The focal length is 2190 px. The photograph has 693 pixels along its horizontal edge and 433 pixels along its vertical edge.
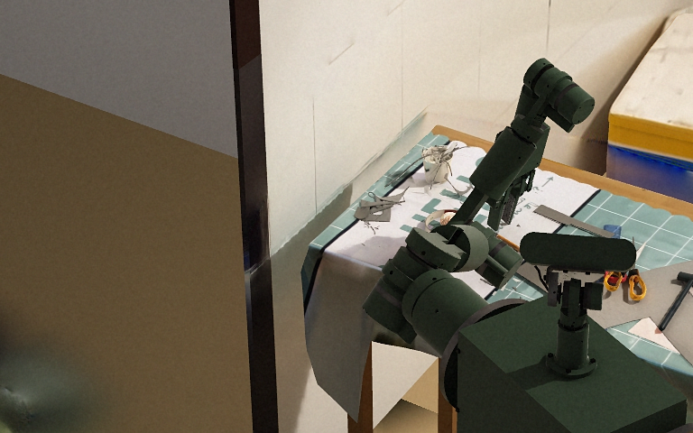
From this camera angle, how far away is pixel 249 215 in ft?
13.075

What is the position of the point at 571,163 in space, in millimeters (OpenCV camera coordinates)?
(549, -129, 5326)

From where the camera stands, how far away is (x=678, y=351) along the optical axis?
3.608 meters

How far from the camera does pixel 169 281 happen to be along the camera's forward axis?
204.58 inches

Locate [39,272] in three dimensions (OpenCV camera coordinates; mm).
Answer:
(-736, 135, 5237)

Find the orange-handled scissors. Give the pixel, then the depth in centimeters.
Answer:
[632, 274], 376.2 centimeters

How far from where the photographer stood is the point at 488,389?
307.2cm

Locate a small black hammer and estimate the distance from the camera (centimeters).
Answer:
(675, 307), 368.9 centimeters

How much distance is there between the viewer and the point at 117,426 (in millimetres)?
4758

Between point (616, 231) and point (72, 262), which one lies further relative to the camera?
point (72, 262)

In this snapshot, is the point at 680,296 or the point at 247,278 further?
the point at 247,278

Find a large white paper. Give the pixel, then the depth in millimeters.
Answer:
[652,335], 3646 millimeters

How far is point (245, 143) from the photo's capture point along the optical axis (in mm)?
3899

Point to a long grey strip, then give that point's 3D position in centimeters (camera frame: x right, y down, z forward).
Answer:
[563,220], at (39.0, 0.7, 392.8)

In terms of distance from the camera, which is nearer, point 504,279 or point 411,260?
point 411,260

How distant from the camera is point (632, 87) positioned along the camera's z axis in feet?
17.426

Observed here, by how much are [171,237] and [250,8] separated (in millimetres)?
1647

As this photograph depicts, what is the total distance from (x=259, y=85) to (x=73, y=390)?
1250 mm

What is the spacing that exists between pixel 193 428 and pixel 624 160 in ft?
4.204

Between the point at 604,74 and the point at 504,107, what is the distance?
565 millimetres

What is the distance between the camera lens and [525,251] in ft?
9.699
